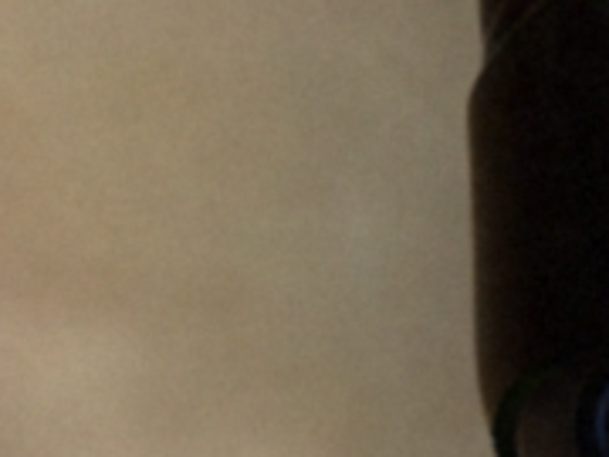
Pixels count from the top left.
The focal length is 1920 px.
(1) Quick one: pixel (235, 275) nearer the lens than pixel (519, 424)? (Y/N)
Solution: N
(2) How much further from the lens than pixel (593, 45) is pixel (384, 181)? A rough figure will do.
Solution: 11 centimeters
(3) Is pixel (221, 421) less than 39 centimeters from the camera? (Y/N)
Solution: Y
